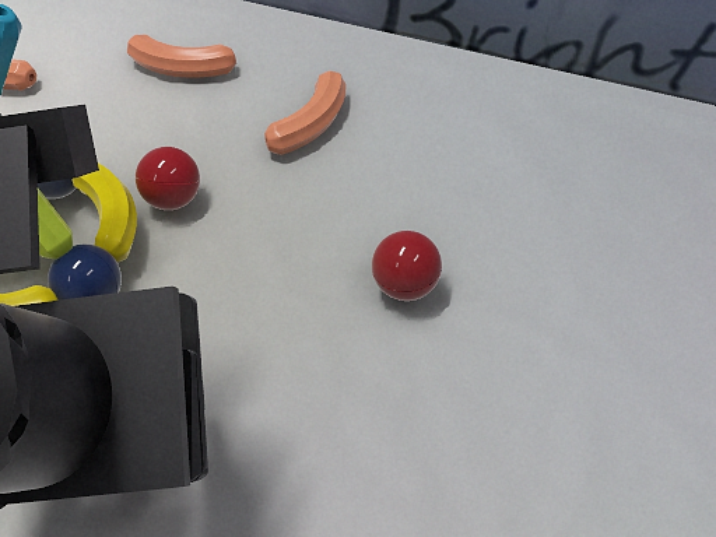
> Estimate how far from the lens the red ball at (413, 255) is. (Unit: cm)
About 40.5 centimetres
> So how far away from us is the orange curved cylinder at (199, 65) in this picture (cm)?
About 54.5 centimetres
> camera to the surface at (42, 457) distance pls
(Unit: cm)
About 24.1 centimetres
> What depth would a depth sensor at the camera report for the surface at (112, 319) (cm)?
About 28.1 centimetres
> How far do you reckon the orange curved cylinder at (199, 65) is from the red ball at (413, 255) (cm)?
About 22.8 centimetres
